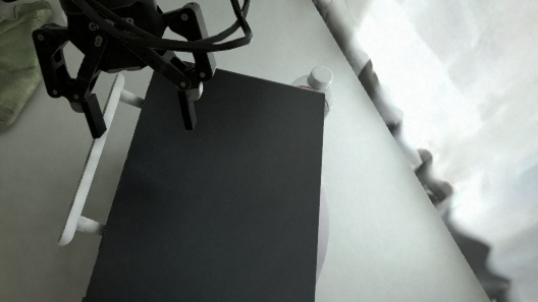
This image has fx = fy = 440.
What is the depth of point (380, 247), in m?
0.669
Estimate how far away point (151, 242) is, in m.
0.401
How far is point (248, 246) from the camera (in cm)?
41.4
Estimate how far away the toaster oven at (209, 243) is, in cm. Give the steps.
Physical size ≈ 26.2 cm
Opposite edges: (63, 225), (324, 258)
Size in the image = √((324 - 63)² + (258 - 225)²) = 263 px
Distance = focal length × physical size / size in the image = 440 × 26.2 / 263 = 43.8 cm
